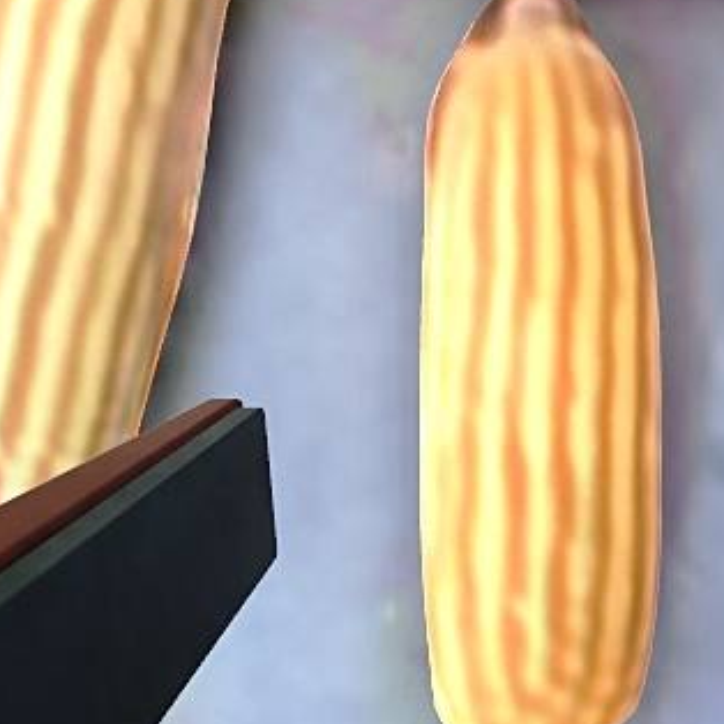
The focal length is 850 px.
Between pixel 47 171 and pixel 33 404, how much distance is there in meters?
0.042

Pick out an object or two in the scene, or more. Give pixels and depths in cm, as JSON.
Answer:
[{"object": "short orange ear", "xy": [554, 210], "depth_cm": 15.1}]

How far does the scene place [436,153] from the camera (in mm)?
168

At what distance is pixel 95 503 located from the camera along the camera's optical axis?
2.81 inches

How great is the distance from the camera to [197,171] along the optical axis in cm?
19.0

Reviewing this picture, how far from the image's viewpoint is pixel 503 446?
0.475ft

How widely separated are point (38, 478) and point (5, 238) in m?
0.043

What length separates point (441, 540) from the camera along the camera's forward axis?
0.151 m

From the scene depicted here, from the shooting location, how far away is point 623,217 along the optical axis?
6.06 inches

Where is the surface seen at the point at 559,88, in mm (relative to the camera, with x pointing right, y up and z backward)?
(37, 49, -158)

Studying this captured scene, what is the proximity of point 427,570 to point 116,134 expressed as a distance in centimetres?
10.0

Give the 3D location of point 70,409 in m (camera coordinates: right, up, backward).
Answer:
(-0.052, -0.010, -0.168)

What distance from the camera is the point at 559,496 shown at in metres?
0.141

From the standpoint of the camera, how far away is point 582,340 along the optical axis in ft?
0.479

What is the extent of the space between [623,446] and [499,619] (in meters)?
0.037
